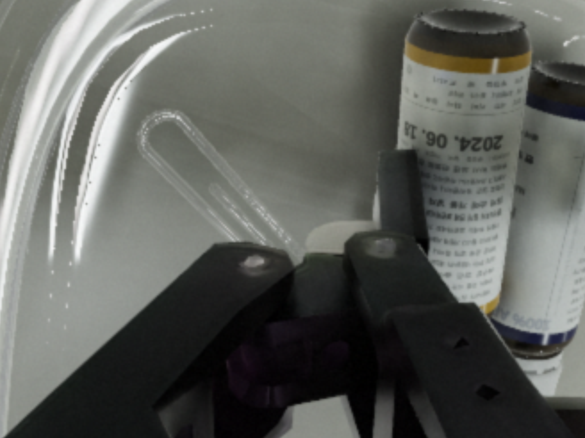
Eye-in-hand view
<question>please estimate depth for point [380, 198]</question>
<answer>approximately 146mm</answer>
<question>Verify: point [366, 396] has smaller depth from the camera than point [544, 216].</question>
<answer>yep</answer>
<question>Tell me the distance from the viewpoint to point [427, 155].</question>
<answer>approximately 163mm</answer>
<question>Between the clear plastic spoon at [236, 214] and point [409, 255], what's the distance?</question>
<answer>approximately 54mm</answer>
<question>Am I right that point [462, 251] is closer to the camera than point [409, 255], or not?</question>
<answer>nope</answer>
